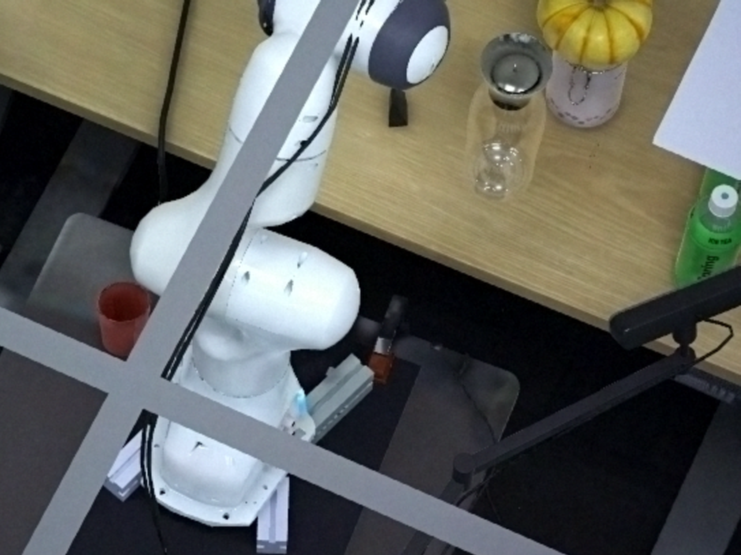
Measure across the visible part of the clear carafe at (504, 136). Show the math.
Actual size ≈ 8.5 cm
Opposite edges: (466, 131), (540, 141)
Size in pixels = √((540 − 466)² + (141 − 131)²) = 75 px
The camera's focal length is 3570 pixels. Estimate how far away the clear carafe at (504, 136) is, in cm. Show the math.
Depth = focal length × actual size / size in pixels = 3570 × 8.5 / 75 = 404.6 cm
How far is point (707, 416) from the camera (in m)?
4.975
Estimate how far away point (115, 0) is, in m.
4.333
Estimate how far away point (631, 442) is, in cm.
495.8
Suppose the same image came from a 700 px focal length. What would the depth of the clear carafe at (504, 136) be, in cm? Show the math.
Depth = focal length × actual size / size in pixels = 700 × 8.5 / 75 = 79.3 cm
